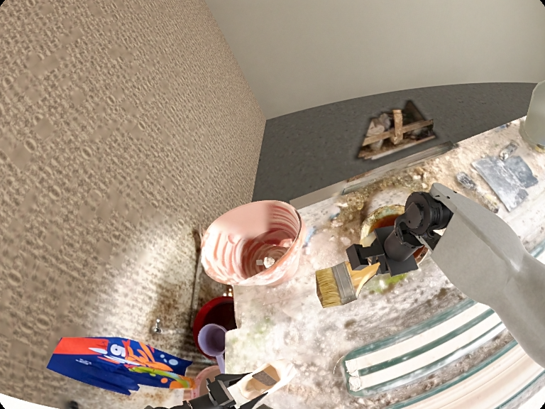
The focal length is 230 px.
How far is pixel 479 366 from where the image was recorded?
0.284 metres

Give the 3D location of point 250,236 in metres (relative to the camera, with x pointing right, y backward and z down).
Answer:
(-0.069, -0.713, 0.100)

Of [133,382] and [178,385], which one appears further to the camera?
[178,385]

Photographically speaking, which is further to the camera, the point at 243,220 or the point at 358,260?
the point at 243,220

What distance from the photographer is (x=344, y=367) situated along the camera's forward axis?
1.417ft

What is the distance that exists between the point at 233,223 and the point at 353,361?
47.9cm

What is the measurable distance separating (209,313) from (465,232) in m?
1.172

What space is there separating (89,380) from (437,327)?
3.320 ft

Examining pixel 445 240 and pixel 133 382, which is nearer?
pixel 445 240

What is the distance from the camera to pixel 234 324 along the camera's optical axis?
1.027 meters

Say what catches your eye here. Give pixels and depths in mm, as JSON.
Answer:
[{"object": "paintbrush", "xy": [337, 290], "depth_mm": 477}, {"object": "cream cup", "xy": [246, 388], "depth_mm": 394}, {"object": "flat blue-grey slab", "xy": [506, 189], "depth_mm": 478}, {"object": "long narrow strip", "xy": [421, 360], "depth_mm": 365}]

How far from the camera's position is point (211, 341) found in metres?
0.924

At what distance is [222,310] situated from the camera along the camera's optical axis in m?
1.089

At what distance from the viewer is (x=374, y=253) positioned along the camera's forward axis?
374mm

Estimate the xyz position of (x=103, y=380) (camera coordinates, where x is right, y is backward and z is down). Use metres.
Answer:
(-0.554, -0.460, 0.580)

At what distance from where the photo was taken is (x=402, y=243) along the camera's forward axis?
333 mm

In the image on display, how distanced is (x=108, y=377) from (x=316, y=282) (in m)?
0.760

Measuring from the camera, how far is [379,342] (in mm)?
440
